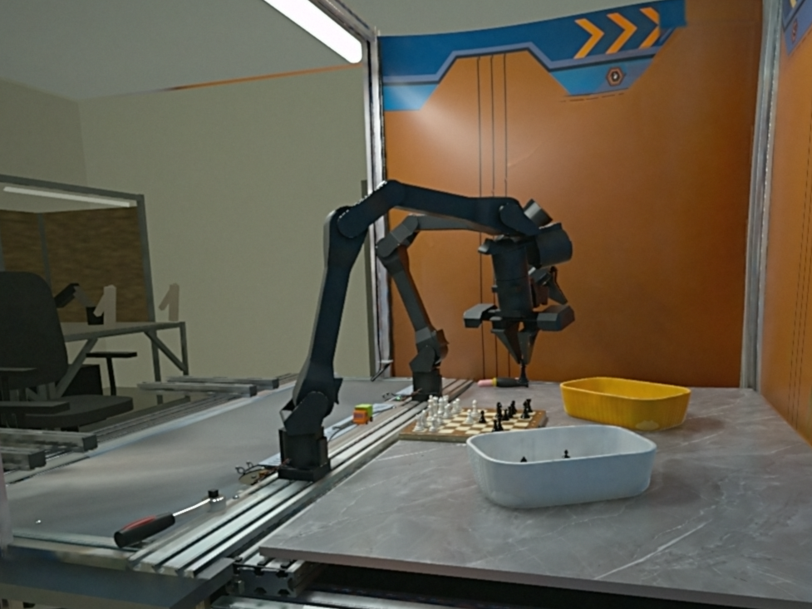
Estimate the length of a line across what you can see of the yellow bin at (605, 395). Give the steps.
True size ≈ 24.1 cm
Opposite edges: (561, 396), (686, 412)
Size in pixels = √((686 − 561)² + (412 − 396)²) = 126 px
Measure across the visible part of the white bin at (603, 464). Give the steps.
True size ≈ 24.1 cm
Opposite edges: (472, 473), (654, 457)
Size in pixels = √((654 − 472)² + (473 − 457)²) = 183 px
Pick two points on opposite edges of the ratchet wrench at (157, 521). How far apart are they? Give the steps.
True size ≈ 14.6 cm
Opposite edges: (113, 539), (225, 496)
Size in pixels = √((225 − 113)² + (539 − 496)²) = 120 px
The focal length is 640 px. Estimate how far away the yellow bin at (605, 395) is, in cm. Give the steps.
Distance from the camera = focal length × true size / size in pixels = 640 × 24.1 / 126 = 122.4 cm
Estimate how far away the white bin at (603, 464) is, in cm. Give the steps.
Distance from the camera = focal length × true size / size in pixels = 640 × 24.1 / 183 = 84.3 cm
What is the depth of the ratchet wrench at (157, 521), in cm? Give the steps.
Distance from the camera = focal length × true size / size in pixels = 640 × 14.6 / 120 = 77.9 cm
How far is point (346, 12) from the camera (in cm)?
159.1
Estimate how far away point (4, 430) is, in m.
1.215
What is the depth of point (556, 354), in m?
1.766
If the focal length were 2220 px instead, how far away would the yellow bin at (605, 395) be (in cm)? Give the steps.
Distance from the camera = focal length × true size / size in pixels = 2220 × 24.1 / 126 = 424.6 cm
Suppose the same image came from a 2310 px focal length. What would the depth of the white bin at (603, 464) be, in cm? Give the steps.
Distance from the camera = focal length × true size / size in pixels = 2310 × 24.1 / 183 = 304.2 cm
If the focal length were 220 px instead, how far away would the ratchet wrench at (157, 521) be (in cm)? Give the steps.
Distance from the camera = focal length × true size / size in pixels = 220 × 14.6 / 120 = 26.8 cm
